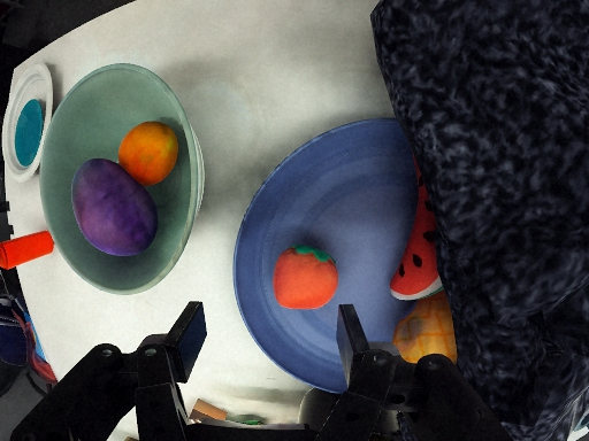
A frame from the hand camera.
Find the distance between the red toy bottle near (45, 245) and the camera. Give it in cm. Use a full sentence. The distance from the camera to the red toy bottle near (45, 245) is 25.5 cm.
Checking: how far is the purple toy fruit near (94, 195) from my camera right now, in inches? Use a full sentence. From the lens, the purple toy fruit near (94, 195) is about 5.9 in away.
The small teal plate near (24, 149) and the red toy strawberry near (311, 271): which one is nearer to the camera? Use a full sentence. Between the small teal plate near (24, 149) and the red toy strawberry near (311, 271), the one that comes first in depth is the red toy strawberry.
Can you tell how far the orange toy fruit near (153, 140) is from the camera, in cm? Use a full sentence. The orange toy fruit near (153, 140) is at a depth of 17.2 cm.
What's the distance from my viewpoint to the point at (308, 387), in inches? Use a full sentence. Along the camera's viewing axis, the point at (308, 387) is 10.5 in out.
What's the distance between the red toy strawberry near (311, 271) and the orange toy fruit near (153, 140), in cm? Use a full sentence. Between the red toy strawberry near (311, 271) and the orange toy fruit near (153, 140), the distance is 14.8 cm.
